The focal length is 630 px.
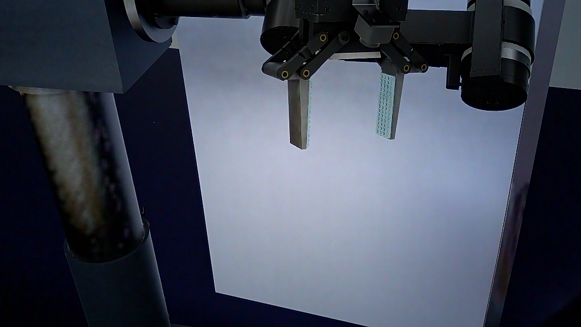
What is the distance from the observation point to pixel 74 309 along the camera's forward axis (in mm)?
2181

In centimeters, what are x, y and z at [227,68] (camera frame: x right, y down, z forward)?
(-16.9, -25.4, 168.9)

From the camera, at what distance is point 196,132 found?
6.054 feet

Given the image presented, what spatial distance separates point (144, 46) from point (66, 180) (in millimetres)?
268

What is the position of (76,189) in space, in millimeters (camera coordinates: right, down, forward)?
(-350, 43, 1028)

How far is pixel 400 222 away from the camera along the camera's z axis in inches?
69.87

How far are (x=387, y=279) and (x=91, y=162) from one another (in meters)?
1.151

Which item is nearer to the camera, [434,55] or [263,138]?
[434,55]

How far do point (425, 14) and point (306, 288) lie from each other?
1437 mm

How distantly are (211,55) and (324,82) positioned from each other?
31.6cm

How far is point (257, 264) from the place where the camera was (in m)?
2.069

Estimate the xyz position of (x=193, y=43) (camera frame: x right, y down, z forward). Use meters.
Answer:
(-0.259, -0.320, 1.681)

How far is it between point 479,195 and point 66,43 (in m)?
1.151

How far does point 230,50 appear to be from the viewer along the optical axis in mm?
1654

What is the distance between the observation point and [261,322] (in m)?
2.091

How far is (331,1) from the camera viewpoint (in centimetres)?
51.8

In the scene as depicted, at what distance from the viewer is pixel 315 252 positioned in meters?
1.950

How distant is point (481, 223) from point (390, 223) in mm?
249

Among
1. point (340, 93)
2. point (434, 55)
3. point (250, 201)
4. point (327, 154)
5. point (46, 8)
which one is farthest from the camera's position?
point (250, 201)

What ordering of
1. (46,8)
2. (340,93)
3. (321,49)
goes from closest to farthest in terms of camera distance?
(321,49) → (46,8) → (340,93)

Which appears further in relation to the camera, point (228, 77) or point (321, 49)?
point (228, 77)

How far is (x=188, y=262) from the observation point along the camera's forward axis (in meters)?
2.353
